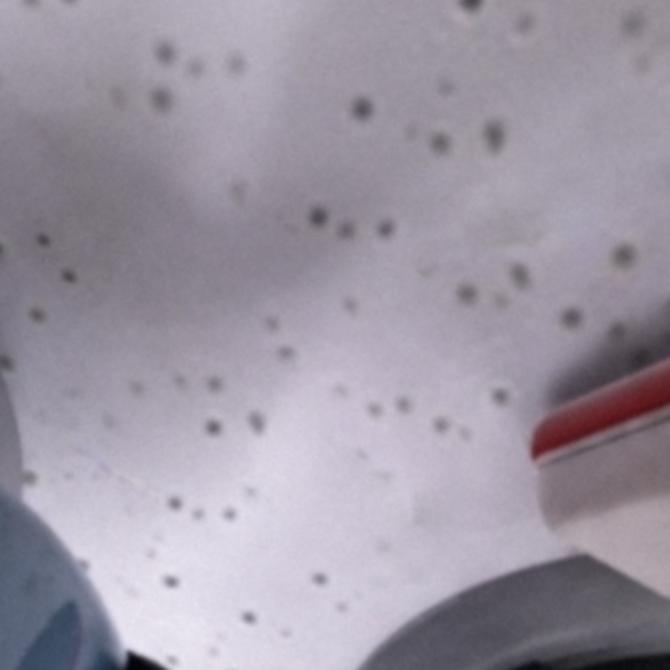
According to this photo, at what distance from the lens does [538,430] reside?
6.74 inches

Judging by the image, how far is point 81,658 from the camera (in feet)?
0.351

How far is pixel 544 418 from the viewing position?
0.173 metres

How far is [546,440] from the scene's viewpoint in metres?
0.168
